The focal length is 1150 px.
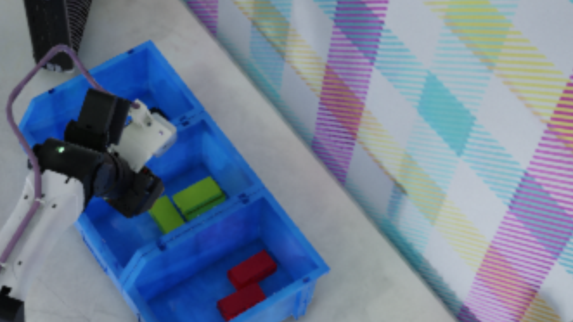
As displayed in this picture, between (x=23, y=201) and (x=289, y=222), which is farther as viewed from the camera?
(x=289, y=222)

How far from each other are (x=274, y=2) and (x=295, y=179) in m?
0.262

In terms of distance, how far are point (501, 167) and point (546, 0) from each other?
27.4cm

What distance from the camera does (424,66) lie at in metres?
1.427

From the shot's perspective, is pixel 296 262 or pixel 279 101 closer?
pixel 296 262

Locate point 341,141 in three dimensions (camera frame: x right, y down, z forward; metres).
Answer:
(0.081, -0.029, 1.716)

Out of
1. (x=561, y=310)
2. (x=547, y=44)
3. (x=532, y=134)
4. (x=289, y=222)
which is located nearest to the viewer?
(x=547, y=44)

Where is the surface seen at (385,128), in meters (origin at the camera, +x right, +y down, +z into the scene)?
(0.134, -0.043, 1.588)

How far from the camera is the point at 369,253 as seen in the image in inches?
65.52

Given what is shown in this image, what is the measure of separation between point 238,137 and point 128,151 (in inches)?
12.68

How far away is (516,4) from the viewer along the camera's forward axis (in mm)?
1219

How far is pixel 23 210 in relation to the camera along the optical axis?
1233 mm

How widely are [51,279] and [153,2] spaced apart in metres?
0.527

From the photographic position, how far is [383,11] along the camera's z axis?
1.445m

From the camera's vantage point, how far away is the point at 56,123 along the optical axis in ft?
5.567

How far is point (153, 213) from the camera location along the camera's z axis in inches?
64.79

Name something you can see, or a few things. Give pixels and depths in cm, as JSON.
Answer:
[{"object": "red block", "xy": [251, 272], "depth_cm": 160.4}, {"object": "blue bin", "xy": [193, 264], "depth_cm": 159.7}, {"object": "green block", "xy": [189, 194], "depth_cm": 164.9}]

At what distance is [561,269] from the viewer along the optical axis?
1.392m
